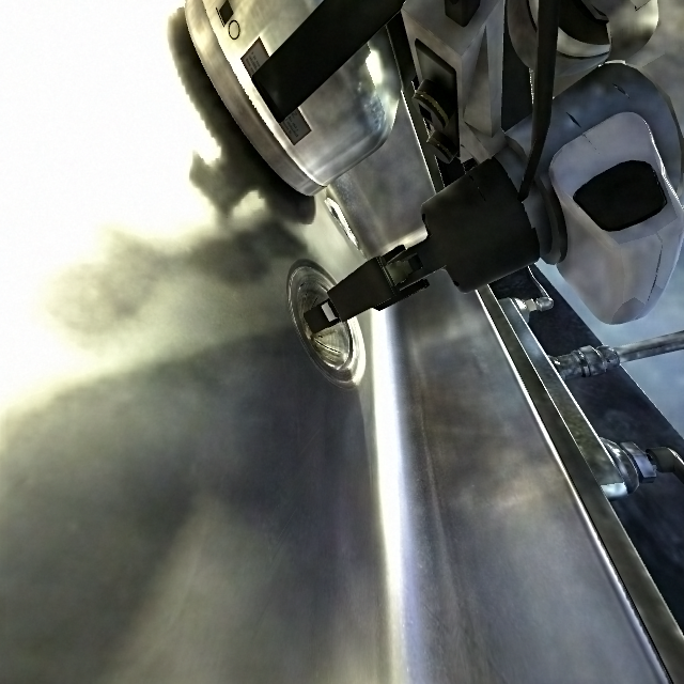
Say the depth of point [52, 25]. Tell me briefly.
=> Point [52, 25] has a depth from the camera of 10.9cm.
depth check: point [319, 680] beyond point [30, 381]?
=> Yes
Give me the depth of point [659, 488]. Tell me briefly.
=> The depth of point [659, 488] is 23.8cm.
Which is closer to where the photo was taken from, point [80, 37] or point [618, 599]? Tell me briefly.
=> From the camera's viewpoint, the closer of point [80, 37] and point [618, 599] is point [80, 37].
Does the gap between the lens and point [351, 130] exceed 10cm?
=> Yes
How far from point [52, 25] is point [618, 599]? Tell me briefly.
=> The distance from point [618, 599] to point [52, 25] is 38.3cm.
